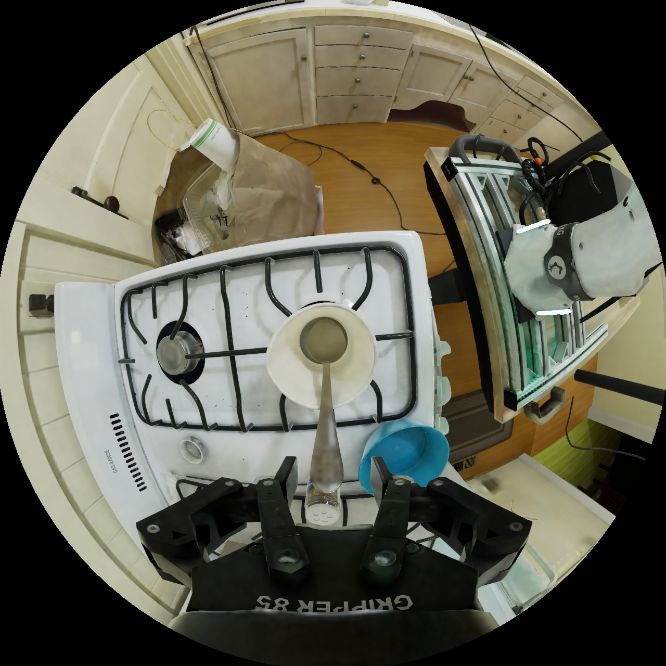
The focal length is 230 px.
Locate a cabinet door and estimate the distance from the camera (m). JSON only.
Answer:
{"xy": [455, 99], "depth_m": 0.807}

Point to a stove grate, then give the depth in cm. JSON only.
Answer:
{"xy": [364, 294], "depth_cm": 25.5}

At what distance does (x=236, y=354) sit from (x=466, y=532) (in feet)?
0.878

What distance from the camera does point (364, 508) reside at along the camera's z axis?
0.285 metres

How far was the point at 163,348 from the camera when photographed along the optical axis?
287 millimetres

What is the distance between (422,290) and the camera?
0.933 ft

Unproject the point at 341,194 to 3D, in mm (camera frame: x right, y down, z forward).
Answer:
(49, -794, 1171)

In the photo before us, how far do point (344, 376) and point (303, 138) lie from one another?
1.605 meters

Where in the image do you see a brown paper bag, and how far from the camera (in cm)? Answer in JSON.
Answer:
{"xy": [278, 183], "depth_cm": 41.2}

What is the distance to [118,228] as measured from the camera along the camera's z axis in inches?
13.04

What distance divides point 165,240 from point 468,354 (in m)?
1.516

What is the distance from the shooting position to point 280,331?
0.182 meters

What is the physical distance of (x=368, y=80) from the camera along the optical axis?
2.410 feet

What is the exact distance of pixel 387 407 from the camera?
30.9cm

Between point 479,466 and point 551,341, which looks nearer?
point 551,341

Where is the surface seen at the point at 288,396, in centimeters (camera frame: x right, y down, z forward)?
(-3.6, 5.2, 18.3)

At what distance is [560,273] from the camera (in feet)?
0.672

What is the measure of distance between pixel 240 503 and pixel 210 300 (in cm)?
29.0

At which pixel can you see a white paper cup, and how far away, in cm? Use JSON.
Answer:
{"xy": [226, 154], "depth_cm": 30.5}

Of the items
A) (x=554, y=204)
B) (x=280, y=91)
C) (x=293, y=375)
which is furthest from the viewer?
(x=280, y=91)

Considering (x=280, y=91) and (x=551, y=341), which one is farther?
(x=280, y=91)
